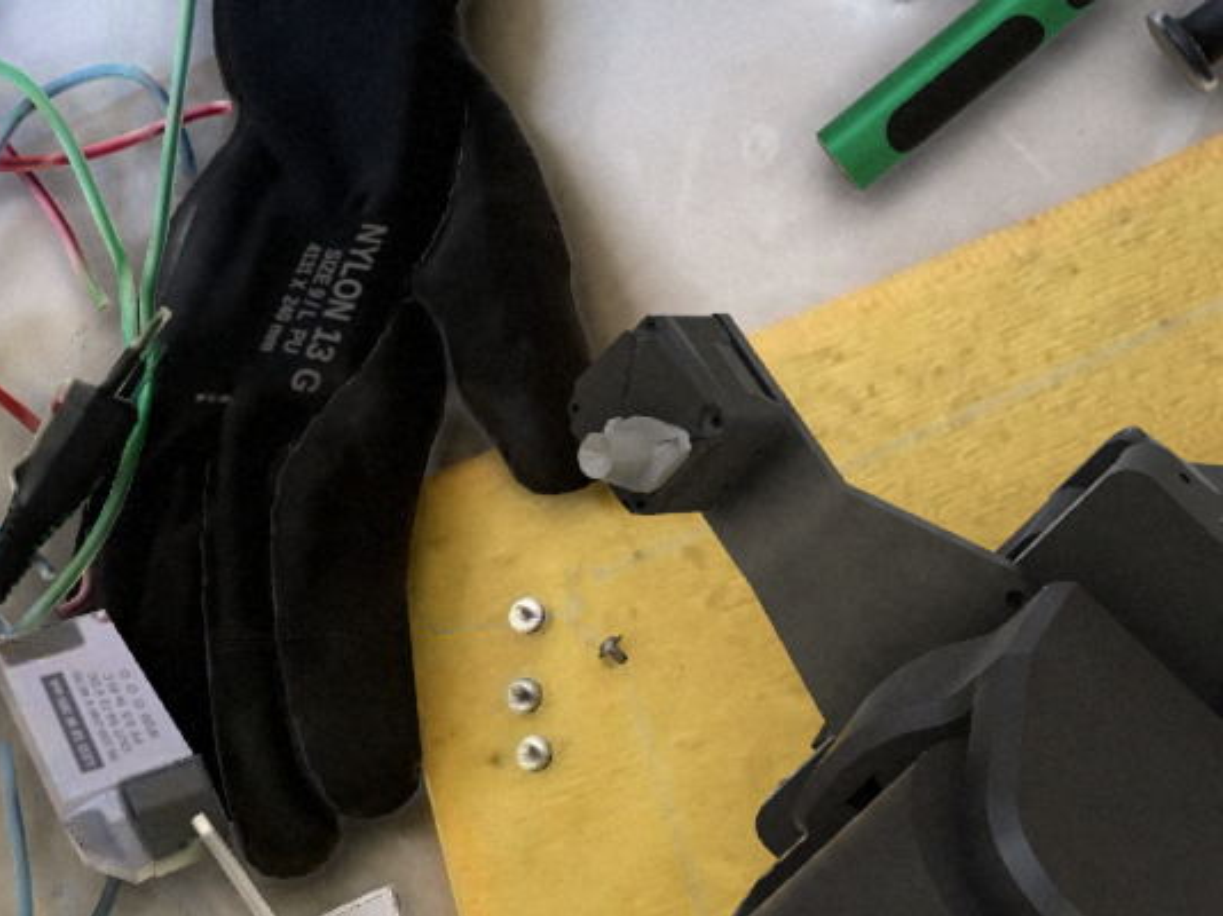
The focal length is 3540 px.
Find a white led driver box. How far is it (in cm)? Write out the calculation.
Pixel: (90, 692)
Opposite edges: (54, 623), (168, 872)
Apparent span = sqrt((168 - 54)^2 + (872 - 623)^2) = 274 px
True span ≈ 6.1 cm
Depth = focal length * true span / apparent span = 3540 * 6.1 / 274 = 78.8 cm
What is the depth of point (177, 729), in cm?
76.1
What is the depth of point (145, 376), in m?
0.783
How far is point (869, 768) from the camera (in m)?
0.558
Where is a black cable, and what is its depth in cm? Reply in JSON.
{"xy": [49, 500], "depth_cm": 77.9}
